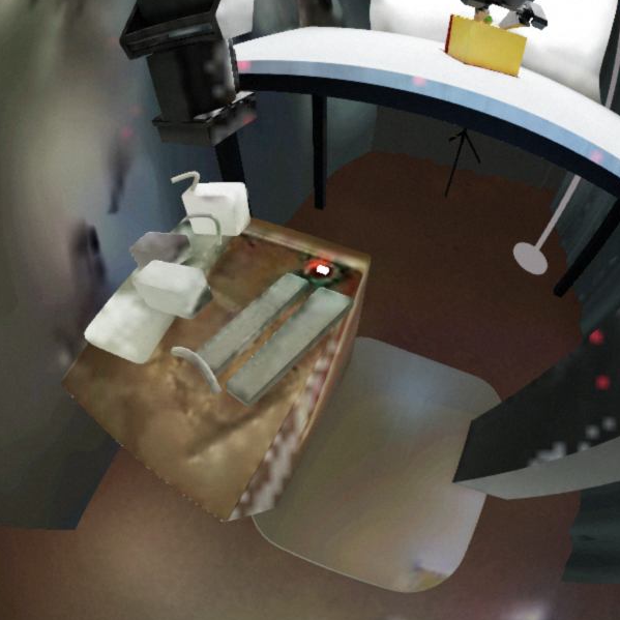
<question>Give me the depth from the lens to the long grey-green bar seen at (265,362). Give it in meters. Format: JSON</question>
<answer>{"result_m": 0.305}</answer>
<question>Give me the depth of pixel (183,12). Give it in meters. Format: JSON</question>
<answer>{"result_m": 0.135}</answer>
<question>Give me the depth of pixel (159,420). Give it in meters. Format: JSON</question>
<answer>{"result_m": 0.286}</answer>
